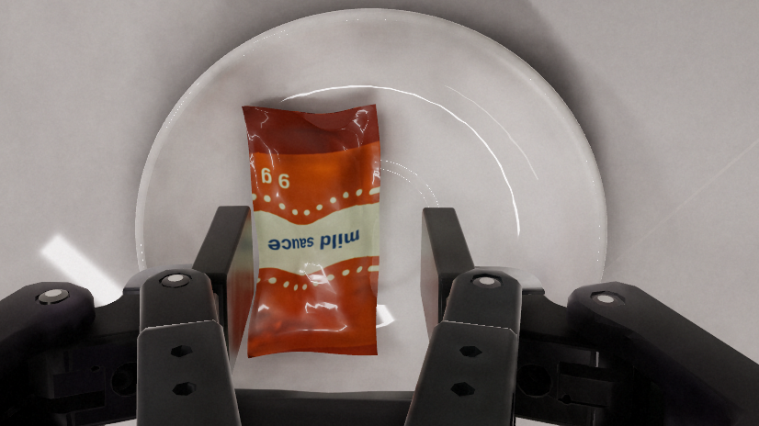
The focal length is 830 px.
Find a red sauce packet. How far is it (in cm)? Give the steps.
Pixel: (335, 172)
Edge pixels: (310, 113), (316, 352)
Apparent size = √((316 − 310)² + (352 − 113)²) = 239 px
Actual size ≈ 6.7 cm
Depth = focal length × actual size ÷ apparent size = 830 × 6.7 ÷ 239 = 23.3 cm
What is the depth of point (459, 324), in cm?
11.7
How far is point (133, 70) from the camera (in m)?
0.22
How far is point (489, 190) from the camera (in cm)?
22.4
